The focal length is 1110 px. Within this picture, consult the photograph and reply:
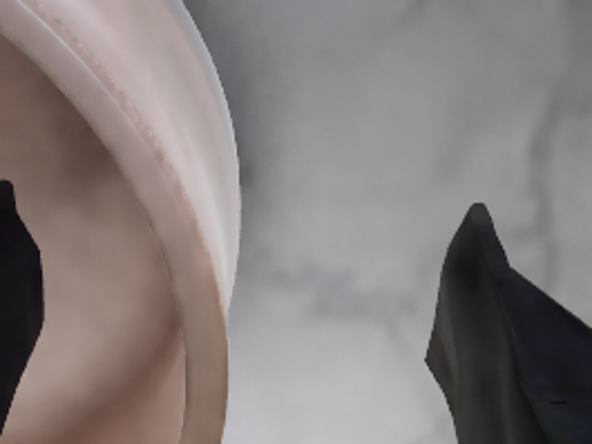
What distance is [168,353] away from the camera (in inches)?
6.27

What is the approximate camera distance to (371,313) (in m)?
0.177

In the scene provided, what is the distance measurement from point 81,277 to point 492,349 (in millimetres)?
82

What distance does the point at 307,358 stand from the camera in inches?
7.10

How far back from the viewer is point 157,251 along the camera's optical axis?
16.3 centimetres

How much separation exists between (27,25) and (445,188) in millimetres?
85

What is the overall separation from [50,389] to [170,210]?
0.078 metres

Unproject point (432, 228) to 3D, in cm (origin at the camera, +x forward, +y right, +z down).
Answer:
(17.0, 2.1, 0.1)

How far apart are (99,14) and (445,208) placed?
0.245 ft

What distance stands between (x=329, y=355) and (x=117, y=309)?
0.118ft

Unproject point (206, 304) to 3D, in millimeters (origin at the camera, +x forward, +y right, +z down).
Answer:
(111, -9, 8)

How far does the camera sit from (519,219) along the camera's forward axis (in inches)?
6.69

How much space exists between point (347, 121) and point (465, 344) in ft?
0.191

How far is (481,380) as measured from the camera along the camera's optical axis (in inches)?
4.14

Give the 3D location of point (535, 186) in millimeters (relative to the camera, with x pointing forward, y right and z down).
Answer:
(168, 36, -5)

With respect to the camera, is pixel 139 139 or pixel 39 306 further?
pixel 39 306

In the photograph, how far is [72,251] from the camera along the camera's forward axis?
0.537 feet

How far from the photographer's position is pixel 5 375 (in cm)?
12.3

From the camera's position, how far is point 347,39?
6.18 inches
